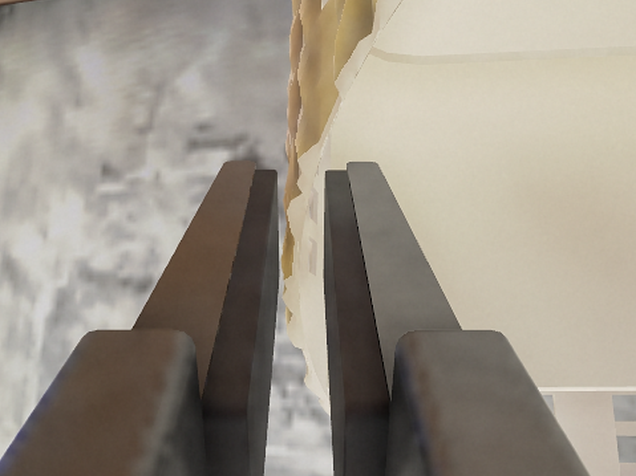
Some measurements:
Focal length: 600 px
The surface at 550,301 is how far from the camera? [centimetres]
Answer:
9.7 centimetres
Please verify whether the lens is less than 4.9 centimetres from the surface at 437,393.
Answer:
yes
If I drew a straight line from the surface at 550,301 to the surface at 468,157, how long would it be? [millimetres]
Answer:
28 millimetres
